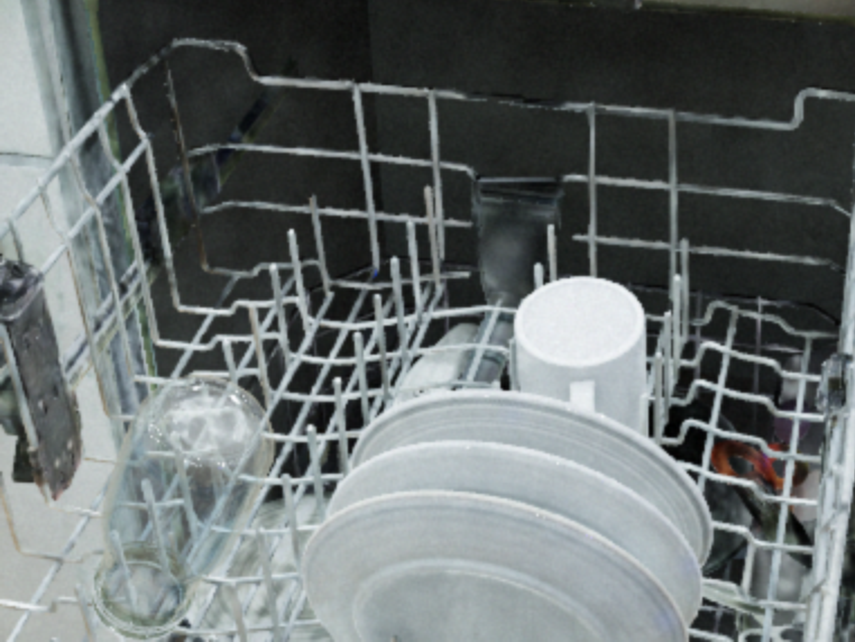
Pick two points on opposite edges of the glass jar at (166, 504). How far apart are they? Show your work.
True span ~ 7.4 cm
Endpoints: (110, 479), (237, 536)
Apparent span = sqrt((237 - 110)**2 + (536 - 479)**2) = 139 px
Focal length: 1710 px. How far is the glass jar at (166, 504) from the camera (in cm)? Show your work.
Depth = focal length * true span / apparent span = 1710 * 7.4 / 139 = 91.0 cm
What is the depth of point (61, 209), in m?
1.226
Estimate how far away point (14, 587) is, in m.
1.466
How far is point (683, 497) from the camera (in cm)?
89.0
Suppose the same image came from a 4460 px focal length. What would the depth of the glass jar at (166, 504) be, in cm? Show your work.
Depth = focal length * true span / apparent span = 4460 * 7.4 / 139 = 237.4 cm
